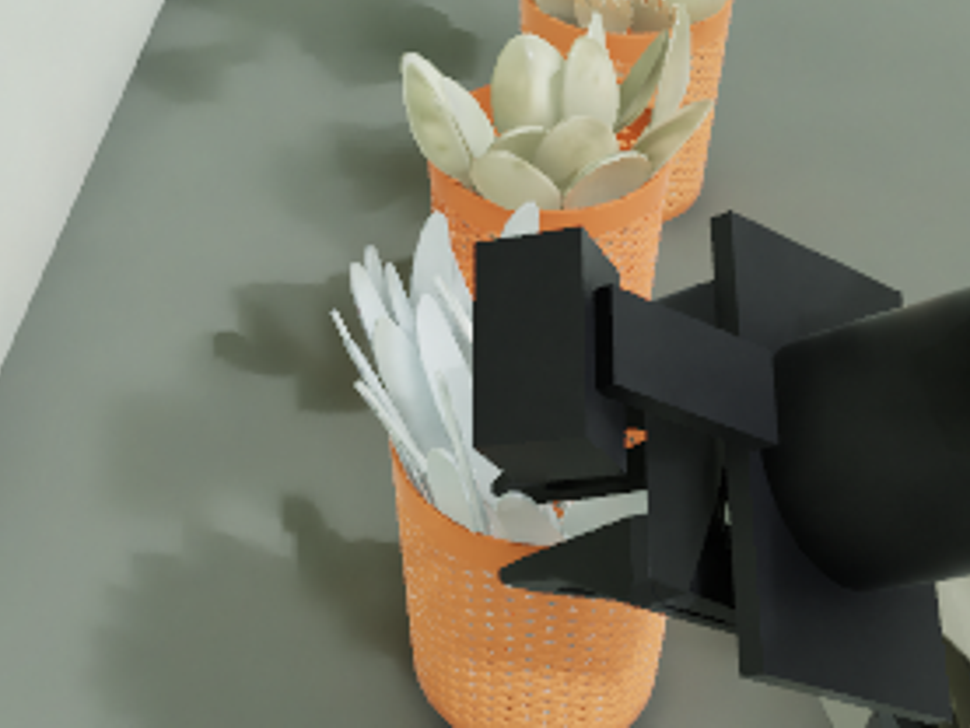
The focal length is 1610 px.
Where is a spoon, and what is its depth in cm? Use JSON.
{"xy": [674, 92], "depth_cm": 59.8}
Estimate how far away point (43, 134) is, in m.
0.743
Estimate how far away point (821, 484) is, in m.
0.329
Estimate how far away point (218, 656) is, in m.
0.568
